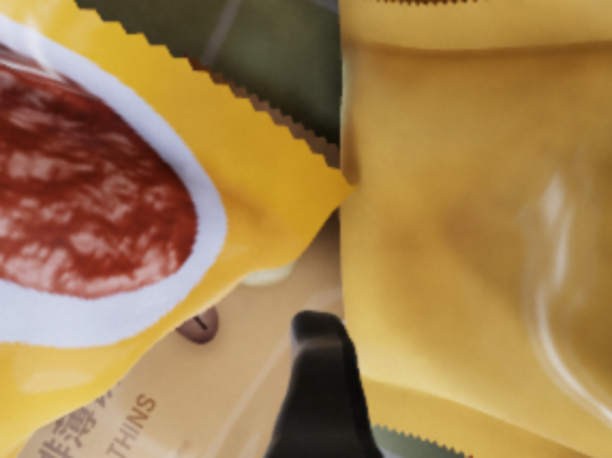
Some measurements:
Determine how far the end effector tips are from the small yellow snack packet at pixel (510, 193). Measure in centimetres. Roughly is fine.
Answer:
roughly 2 cm
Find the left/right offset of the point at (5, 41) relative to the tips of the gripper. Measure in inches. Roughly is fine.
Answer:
left: 3 in
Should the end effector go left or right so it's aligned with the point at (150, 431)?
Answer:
left
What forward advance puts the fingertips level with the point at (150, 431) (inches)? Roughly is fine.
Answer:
roughly 1 in
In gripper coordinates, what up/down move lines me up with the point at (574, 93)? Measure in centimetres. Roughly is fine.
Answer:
up: 4 cm
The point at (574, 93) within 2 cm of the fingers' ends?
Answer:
no
